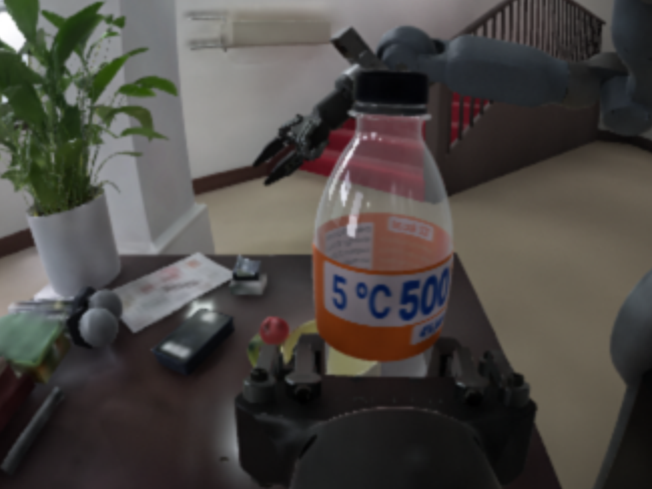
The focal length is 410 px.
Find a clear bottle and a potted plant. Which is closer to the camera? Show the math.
Clear bottle: at (378, 253), depth ~ 15.3 cm
Potted plant: at (77, 253), depth ~ 56.6 cm
Compare the depths: 15.3 < 56.6
Closer: clear bottle
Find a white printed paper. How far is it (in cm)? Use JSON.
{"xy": [167, 281], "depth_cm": 64.5}
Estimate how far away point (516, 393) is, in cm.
10.9
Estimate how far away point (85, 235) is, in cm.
57.1
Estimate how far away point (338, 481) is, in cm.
6.1
